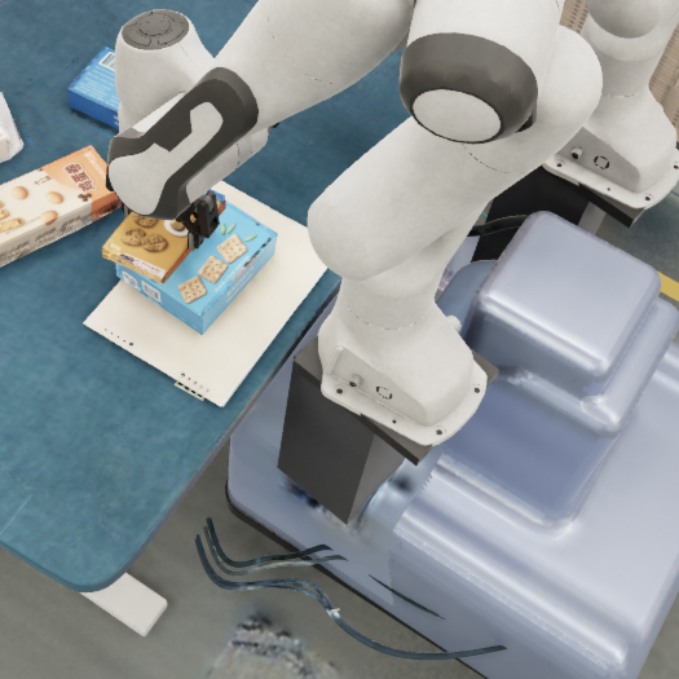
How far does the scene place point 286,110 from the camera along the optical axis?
1.00 meters

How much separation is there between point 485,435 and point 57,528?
26.30 inches

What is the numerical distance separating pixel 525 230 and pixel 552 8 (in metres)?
0.75

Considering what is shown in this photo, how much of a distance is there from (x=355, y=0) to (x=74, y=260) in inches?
29.90

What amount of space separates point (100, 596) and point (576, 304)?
3.310 feet

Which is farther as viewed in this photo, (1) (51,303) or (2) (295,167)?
(2) (295,167)

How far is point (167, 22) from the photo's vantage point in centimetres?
116.4

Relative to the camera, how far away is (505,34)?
83.2cm

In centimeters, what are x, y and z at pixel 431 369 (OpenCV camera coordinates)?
(11.0, 3.5, 138.5)

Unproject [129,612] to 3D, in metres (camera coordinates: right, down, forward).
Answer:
(-0.365, 0.476, 2.015)

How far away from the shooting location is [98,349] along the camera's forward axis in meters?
1.46

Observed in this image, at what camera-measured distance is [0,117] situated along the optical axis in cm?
162.2

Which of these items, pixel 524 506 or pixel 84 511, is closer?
pixel 84 511

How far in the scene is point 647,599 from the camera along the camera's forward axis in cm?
175.0

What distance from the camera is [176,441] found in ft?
4.62

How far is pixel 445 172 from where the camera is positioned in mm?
1047

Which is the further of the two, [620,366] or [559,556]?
[559,556]

